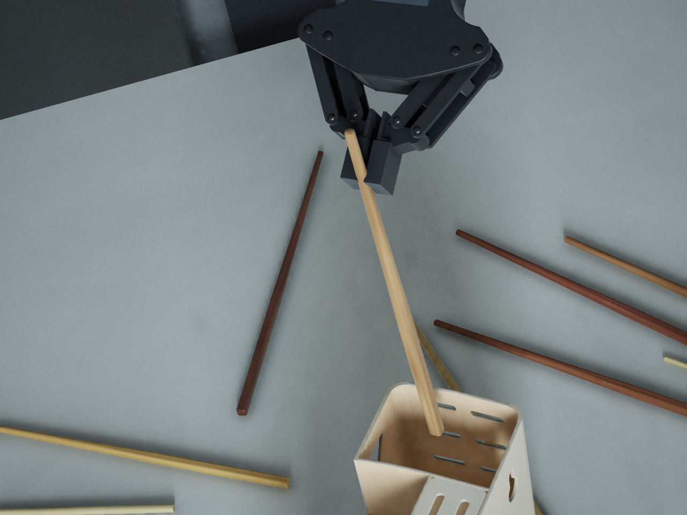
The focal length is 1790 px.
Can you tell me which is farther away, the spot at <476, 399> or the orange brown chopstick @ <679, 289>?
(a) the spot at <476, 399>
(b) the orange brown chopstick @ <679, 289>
b
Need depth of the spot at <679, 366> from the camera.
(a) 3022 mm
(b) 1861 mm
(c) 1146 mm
c
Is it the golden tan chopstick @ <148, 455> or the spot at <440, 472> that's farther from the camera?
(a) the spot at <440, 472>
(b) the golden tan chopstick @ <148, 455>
b
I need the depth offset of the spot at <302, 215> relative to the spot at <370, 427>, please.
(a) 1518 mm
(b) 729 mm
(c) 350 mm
c
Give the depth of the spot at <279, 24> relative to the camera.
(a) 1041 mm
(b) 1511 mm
b
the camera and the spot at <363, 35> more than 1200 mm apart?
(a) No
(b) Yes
a
